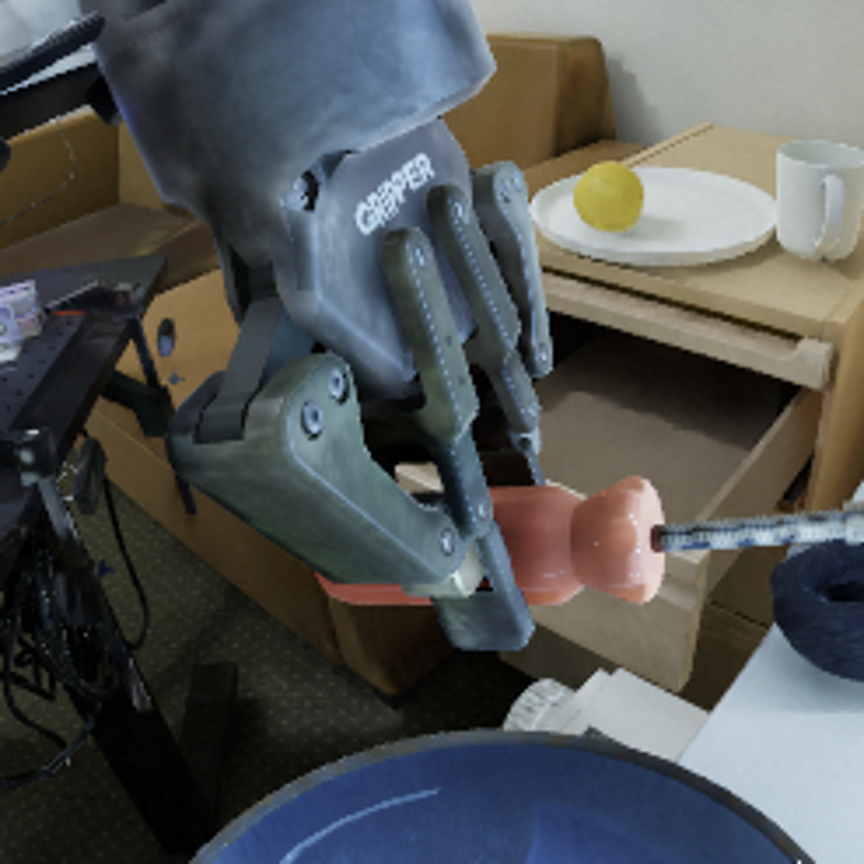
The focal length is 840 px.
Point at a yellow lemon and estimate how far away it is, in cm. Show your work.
Pixel: (613, 194)
Opposite edges: (573, 195), (642, 195)
Size in the image = 642 - 573 = 69 px
Physical size ≈ 6.8 cm
Depth = focal length × physical size / size in the image = 840 × 6.8 / 69 = 82.8 cm
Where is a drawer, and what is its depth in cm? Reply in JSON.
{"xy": [802, 355], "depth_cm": 64.2}
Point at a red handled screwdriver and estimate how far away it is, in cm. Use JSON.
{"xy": [585, 550], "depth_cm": 18.8}
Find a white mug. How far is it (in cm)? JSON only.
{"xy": [816, 194], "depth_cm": 69.4}
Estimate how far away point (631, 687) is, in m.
0.496
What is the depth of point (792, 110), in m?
1.141
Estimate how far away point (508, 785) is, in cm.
23.0
